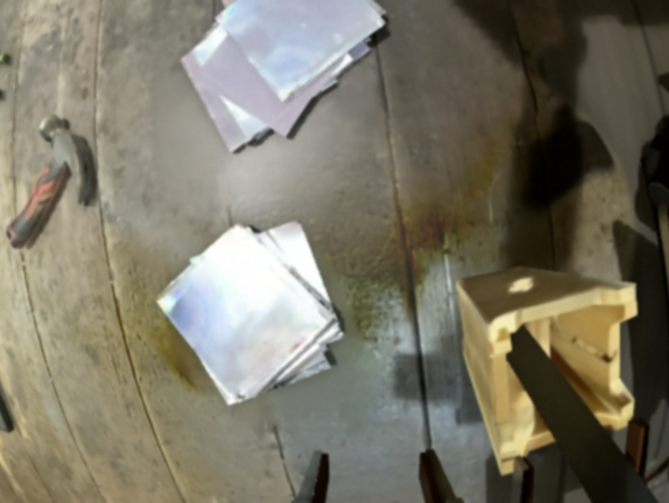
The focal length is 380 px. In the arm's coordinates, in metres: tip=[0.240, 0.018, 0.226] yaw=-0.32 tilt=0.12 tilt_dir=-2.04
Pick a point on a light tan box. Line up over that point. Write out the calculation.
Light tan box: at (489, 300)
Where the gripper would land: (373, 333)
Error right in the picture ≈ 0.072 m
Error up in the picture ≈ 0.062 m
Picture right, in the arm's axes = (cos(yaw), sin(yaw)) = (cos(-0.32), sin(-0.32)) = (0.949, -0.315)
Picture up, in the arm's axes = (-sin(yaw), cos(yaw)) = (0.315, 0.949)
Move = error right × picture right + error up × picture up = 0.072 × (0.949, -0.315) + 0.062 × (0.315, 0.949) = (0.088, 0.036) m
New position = tip + move = (0.240, 0.018) + (0.088, 0.036) = (0.328, 0.054) m
Distance to move = √(0.088² + 0.036²) = 0.095 m
Lined up before moving (within 0.02 m)? 0.095 ≥ 0.02, so no
